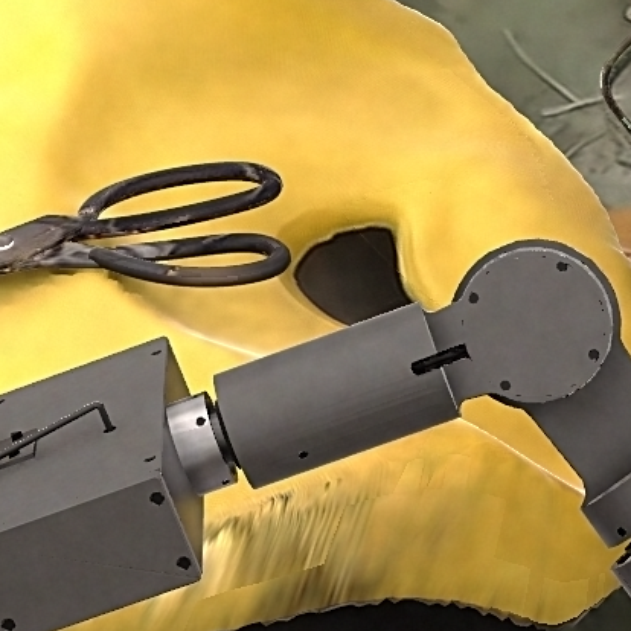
Query: Depth-wise, which is further back, pixel (381,511) or pixel (581,377)?
Result: pixel (381,511)
Query: How far is the dark scissors at pixel (12,256) to pixel (354,147) in centimeters? Leave out the unit.
Result: 27
Query: how far pixel (176,302) from pixel (581,587)
I need it in centimeters. Leave out the unit.
Result: 25
Query: Find the depth of the dark scissors at pixel (12,256). I need it in centimeters. Leave out the unit.
Result: 150
Query: quick check: pixel (397,5) or pixel (176,302) closer to cam?
Result: pixel (176,302)
Query: how far pixel (381,511) from pixel (397,5)
I need it in centimeters. Leave out the unit.
Result: 55
Query: Report the depth value at pixel (60,313). I need it in centimeters. Leave out the unit.
Result: 149
